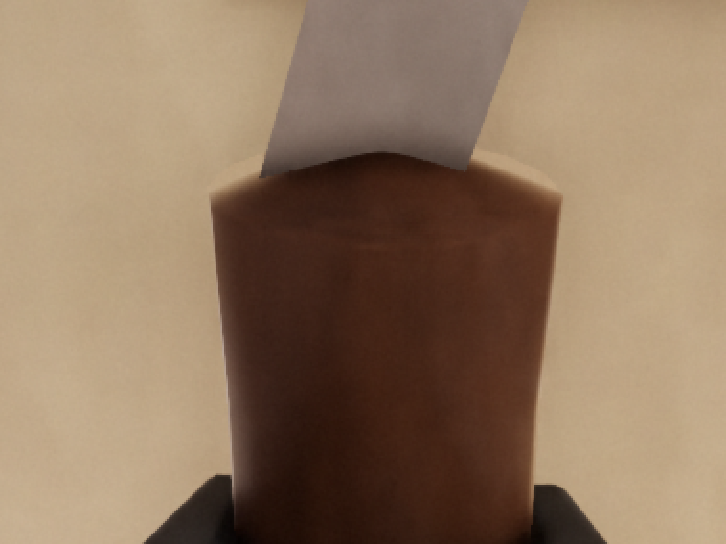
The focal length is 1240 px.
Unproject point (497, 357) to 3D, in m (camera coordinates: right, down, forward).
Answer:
(0.010, 0.006, 0.088)

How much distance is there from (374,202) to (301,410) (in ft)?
0.054

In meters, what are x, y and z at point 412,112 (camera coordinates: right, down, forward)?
(0.003, -0.011, 0.086)

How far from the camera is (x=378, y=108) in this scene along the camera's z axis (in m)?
0.086

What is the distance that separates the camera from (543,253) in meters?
0.087

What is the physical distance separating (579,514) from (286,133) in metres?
0.042

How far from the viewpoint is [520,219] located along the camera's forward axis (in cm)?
8.5

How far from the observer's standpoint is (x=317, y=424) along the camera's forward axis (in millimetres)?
89

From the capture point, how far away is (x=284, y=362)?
0.289 feet

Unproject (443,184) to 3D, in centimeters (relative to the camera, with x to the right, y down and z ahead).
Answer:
(0.6, -0.6, 8.6)

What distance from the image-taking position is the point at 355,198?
3.34 inches

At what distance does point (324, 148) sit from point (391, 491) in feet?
0.084

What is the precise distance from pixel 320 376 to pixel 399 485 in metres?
0.011

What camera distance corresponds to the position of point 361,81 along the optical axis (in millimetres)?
85

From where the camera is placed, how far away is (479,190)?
0.284 ft

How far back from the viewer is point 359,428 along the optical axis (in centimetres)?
8.9

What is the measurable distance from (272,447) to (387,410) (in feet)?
0.034
